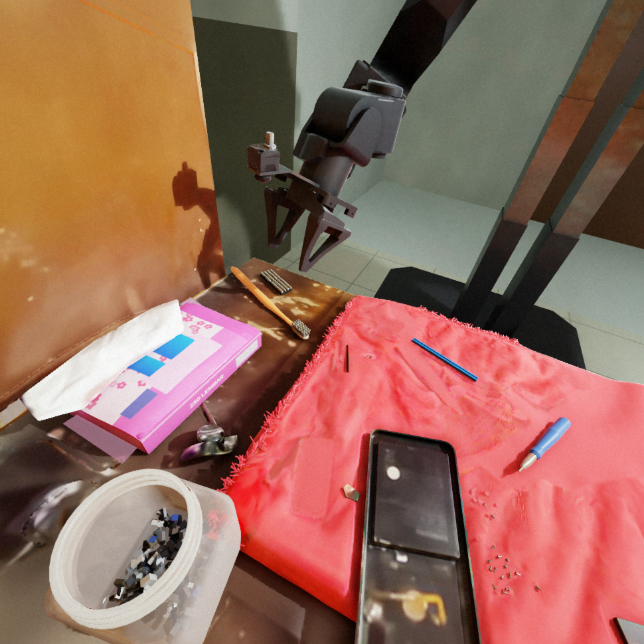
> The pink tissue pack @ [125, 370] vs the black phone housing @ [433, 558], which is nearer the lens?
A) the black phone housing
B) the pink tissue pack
A) the black phone housing
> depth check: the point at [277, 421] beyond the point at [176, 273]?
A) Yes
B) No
B) No
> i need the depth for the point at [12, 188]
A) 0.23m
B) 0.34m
A) 0.23m
